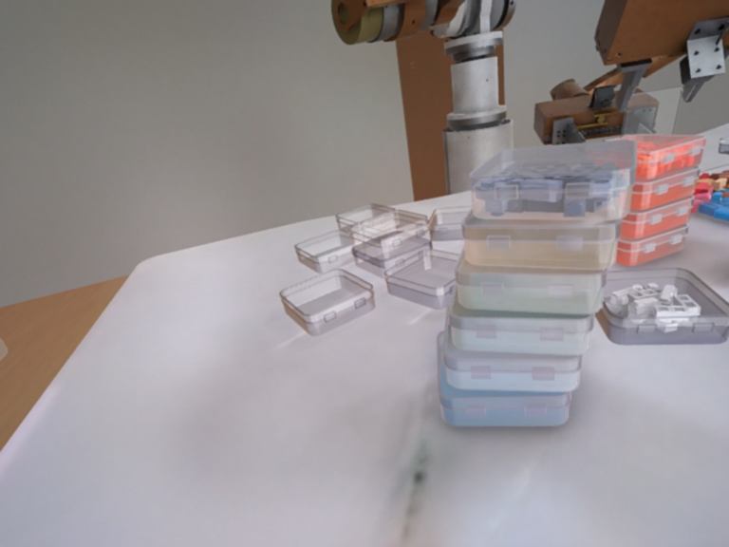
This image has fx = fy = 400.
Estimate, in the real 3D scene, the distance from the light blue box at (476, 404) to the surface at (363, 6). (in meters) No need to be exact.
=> 0.39 meters
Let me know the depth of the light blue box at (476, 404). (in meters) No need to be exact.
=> 0.17 meters
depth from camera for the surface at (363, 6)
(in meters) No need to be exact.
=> 0.39 meters
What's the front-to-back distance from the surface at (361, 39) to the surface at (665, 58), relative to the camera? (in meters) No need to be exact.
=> 0.28 meters
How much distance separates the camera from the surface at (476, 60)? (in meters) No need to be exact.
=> 0.85 meters
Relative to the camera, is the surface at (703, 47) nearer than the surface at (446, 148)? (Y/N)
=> Y
